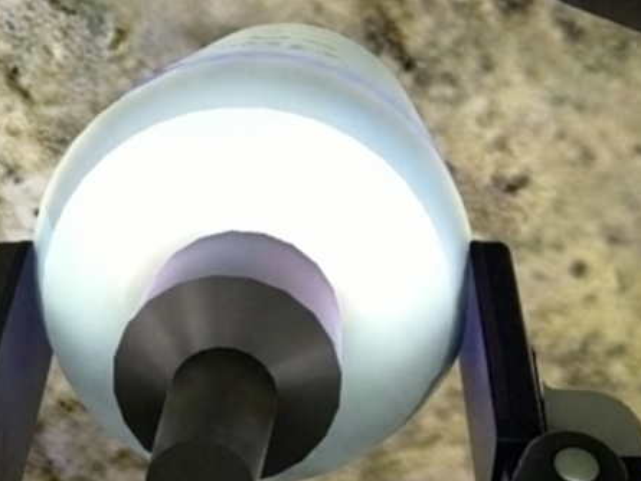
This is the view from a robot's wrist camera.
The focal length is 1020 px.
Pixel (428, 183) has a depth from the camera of fourteen centimetres.
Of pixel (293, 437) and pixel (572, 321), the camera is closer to pixel (293, 437).
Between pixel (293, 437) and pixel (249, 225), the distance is three centimetres.
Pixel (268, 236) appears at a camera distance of thirteen centimetres.
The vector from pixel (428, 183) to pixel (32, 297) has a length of six centimetres.
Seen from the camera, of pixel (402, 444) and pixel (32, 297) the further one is pixel (402, 444).
